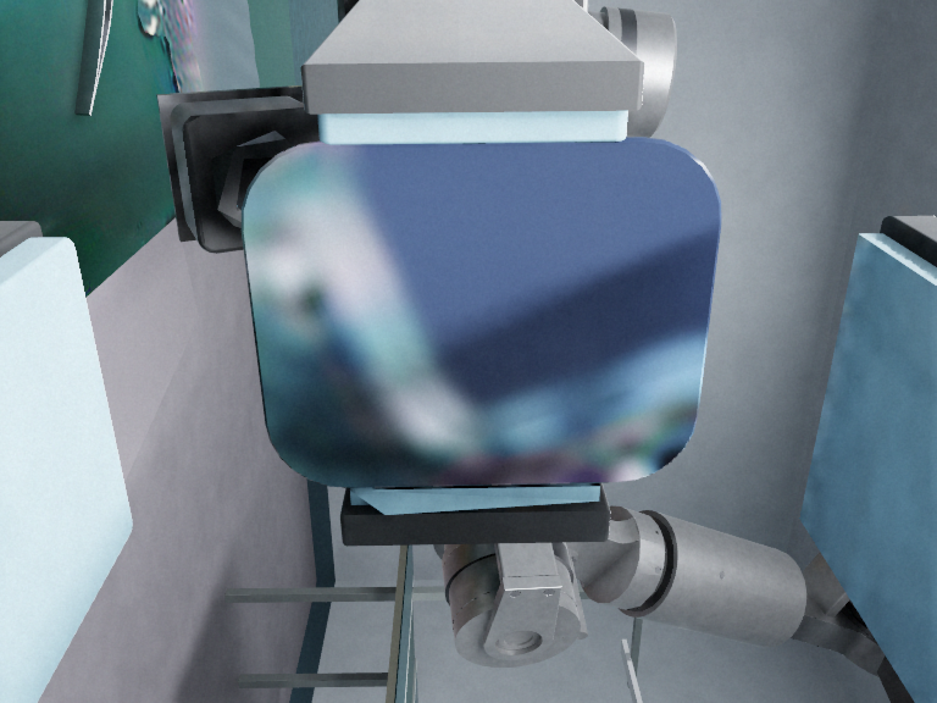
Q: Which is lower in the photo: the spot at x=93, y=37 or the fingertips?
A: the fingertips
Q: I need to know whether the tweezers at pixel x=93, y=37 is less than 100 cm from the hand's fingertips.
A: yes
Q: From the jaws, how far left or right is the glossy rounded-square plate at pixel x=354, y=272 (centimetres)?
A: left by 1.1
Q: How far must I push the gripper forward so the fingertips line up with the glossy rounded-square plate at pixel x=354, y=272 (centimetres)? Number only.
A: 1.4
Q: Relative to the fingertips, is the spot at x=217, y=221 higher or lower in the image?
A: higher
